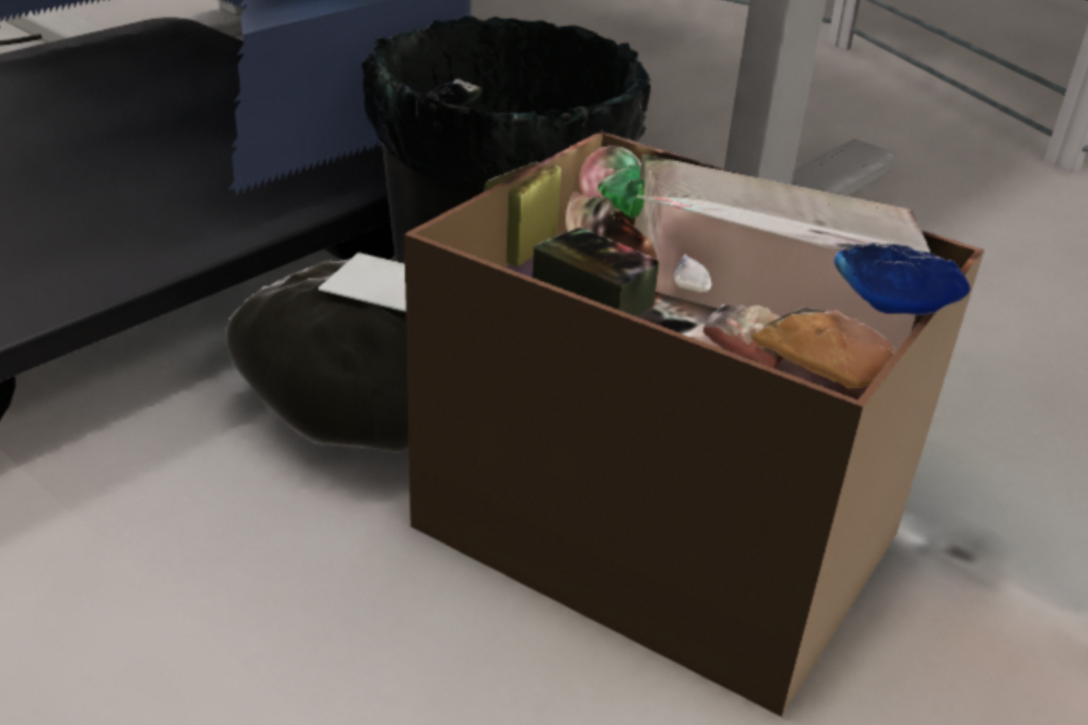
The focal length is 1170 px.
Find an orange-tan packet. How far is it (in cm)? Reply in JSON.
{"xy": [810, 328], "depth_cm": 74.8}
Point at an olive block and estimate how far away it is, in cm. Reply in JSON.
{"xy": [532, 204], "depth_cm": 90.0}
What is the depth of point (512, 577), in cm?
92.4
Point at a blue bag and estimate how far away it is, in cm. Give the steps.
Pixel: (917, 288)
Edge pixels: (842, 276), (968, 283)
Size in the image = √((968 − 842)² + (283 − 276)²) = 126 px
Physical size ≈ 7.9 cm
Depth = focal length × physical size ÷ size in the image = 1170 × 7.9 ÷ 126 = 73.4 cm
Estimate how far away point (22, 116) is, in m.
1.300
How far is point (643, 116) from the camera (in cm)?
103.2
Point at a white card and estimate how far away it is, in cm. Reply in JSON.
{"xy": [365, 274], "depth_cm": 99.3}
